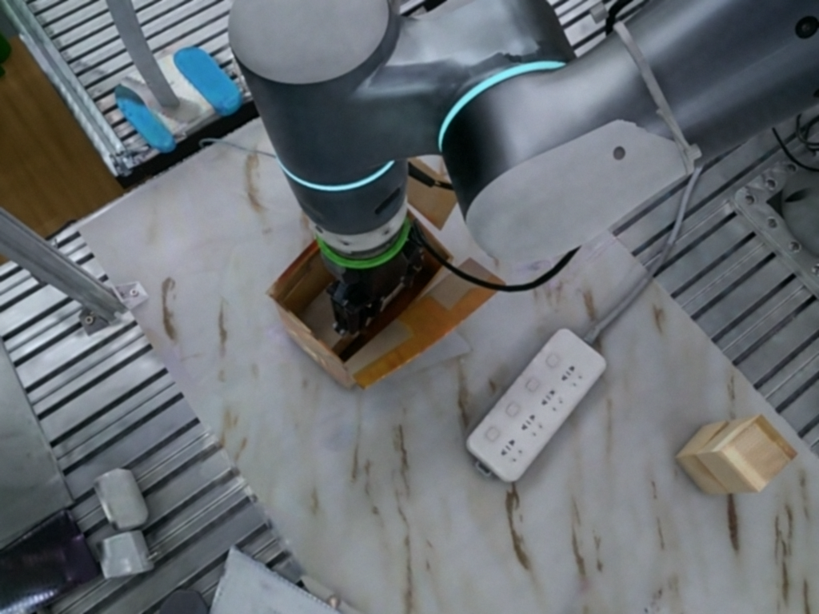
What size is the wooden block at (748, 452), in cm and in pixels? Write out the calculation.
True size ≈ 8.8 cm
Opposite edges: (719, 480), (775, 428)
Size in the image = √((775 - 719)² + (480 - 428)²) = 76 px
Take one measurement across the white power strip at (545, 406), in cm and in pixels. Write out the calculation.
True size ≈ 7.8 cm
Opposite edges: (515, 381), (563, 421)
Size in the image = √((563 - 515)² + (421 - 381)²) = 62 px
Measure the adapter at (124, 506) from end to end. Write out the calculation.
True size ≈ 7.2 cm
Opposite edges: (109, 471), (133, 527)
Size in the image = √((133 - 109)² + (527 - 471)²) = 61 px
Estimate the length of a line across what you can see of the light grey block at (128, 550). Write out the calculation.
True size ≈ 4.6 cm
Opposite edges: (123, 533), (135, 573)
Size in the image = √((135 - 123)² + (573 - 533)²) = 42 px
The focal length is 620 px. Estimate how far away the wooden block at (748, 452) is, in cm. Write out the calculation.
Distance = focal length · true size / size in the image = 620 · 8.8 / 76 = 71.8 cm
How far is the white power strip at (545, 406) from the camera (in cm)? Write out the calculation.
Distance = focal length · true size / size in the image = 620 · 7.8 / 62 = 78.0 cm
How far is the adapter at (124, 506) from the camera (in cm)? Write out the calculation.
Distance = focal length · true size / size in the image = 620 · 7.2 / 61 = 73.2 cm
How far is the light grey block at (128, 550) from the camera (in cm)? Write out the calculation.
Distance = focal length · true size / size in the image = 620 · 4.6 / 42 = 67.9 cm
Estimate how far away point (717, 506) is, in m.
0.79
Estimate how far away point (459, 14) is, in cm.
37.6
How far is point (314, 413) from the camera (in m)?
0.80
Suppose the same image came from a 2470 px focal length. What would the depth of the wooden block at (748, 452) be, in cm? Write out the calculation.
Distance = focal length · true size / size in the image = 2470 · 8.8 / 76 = 286.0 cm
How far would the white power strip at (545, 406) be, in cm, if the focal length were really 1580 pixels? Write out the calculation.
Distance = focal length · true size / size in the image = 1580 · 7.8 / 62 = 198.8 cm
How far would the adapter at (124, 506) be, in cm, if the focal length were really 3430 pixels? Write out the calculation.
Distance = focal length · true size / size in the image = 3430 · 7.2 / 61 = 404.9 cm
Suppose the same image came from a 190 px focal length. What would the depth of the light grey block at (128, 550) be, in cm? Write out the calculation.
Distance = focal length · true size / size in the image = 190 · 4.6 / 42 = 20.8 cm
